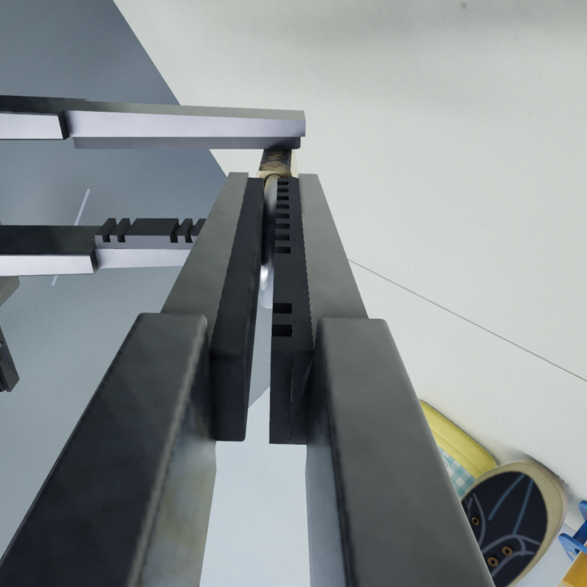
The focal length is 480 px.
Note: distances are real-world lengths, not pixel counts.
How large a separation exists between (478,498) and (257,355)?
0.541 metres

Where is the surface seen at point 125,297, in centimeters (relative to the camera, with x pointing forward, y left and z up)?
(108.0, 38.8, -0.9)

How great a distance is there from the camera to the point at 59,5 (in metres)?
1.531

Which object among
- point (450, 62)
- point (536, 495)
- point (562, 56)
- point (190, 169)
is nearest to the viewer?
point (562, 56)

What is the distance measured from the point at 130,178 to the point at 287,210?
1251 mm

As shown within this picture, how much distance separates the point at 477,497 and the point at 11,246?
559 mm

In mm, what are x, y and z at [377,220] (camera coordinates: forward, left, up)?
(401, -69, 60)

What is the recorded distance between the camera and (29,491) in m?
0.929

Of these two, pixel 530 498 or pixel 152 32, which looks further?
pixel 530 498

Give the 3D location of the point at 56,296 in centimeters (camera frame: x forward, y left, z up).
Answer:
(110.1, 56.1, -0.8)

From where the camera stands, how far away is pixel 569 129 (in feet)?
0.690

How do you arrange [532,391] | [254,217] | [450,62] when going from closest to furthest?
[254,217] < [450,62] < [532,391]

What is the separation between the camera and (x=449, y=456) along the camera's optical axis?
64.3 centimetres

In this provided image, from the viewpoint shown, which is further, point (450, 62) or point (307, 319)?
point (450, 62)

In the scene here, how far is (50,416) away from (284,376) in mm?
1106

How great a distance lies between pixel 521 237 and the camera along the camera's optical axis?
0.929 feet

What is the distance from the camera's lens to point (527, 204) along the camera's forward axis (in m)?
0.261

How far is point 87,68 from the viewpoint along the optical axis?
1399 mm

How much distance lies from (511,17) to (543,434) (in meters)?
0.397

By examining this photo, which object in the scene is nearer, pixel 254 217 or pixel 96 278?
pixel 254 217

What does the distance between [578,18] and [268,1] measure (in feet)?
0.614

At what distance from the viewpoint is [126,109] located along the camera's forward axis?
11.1 centimetres

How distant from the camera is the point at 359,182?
0.377 m
